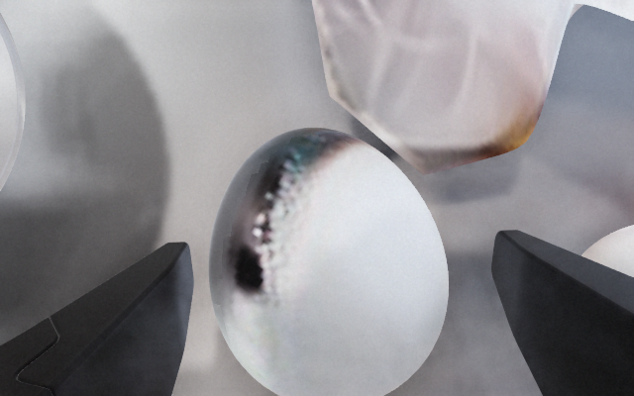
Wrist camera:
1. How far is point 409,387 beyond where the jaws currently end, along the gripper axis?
1.0 cm
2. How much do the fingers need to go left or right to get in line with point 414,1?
right 1.3 cm
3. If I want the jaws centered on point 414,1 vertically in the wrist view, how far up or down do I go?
up 4.9 cm
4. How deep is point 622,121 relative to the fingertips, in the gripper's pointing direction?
4.0 cm
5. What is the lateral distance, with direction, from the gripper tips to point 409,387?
right 1.9 cm
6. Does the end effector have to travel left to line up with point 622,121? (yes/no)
no
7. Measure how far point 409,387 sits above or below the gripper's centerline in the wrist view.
down 4.4 cm
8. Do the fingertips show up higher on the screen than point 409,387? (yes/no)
yes
